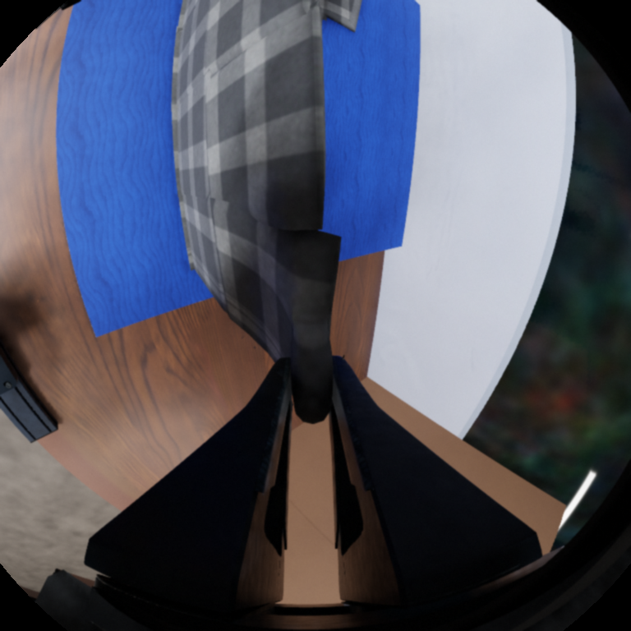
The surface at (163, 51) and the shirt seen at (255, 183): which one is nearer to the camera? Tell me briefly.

Looks like the shirt seen at (255, 183).

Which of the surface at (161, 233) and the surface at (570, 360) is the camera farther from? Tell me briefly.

The surface at (570, 360), I'd say.

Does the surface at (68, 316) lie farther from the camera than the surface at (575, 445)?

Nope

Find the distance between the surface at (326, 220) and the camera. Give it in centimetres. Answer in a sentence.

I'd estimate 33.9cm.

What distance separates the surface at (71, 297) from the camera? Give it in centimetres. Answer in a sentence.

The camera is 24.5cm from the surface at (71, 297).

